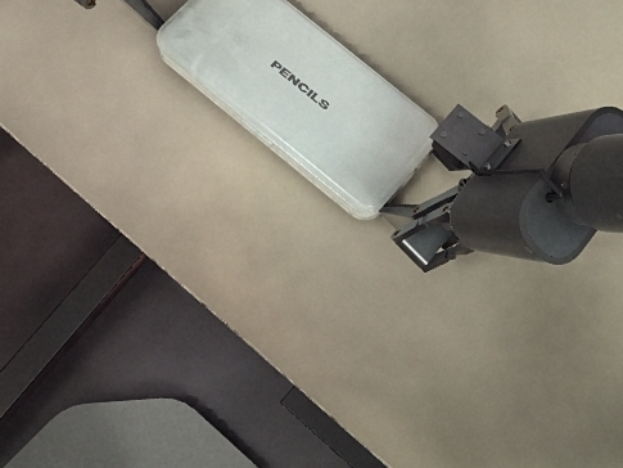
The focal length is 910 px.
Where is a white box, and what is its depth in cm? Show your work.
Location: (248, 25)
Opposite edges: (189, 0), (408, 179)
Size in pixels = √((408 − 189)² + (179 − 0)²) = 283 px
Actual size ≈ 20.2 cm
Distance = focal length × actual size / size in pixels = 910 × 20.2 / 283 = 65.0 cm
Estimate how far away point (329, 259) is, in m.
0.631
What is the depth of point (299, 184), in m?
0.645
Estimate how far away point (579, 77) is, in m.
0.697
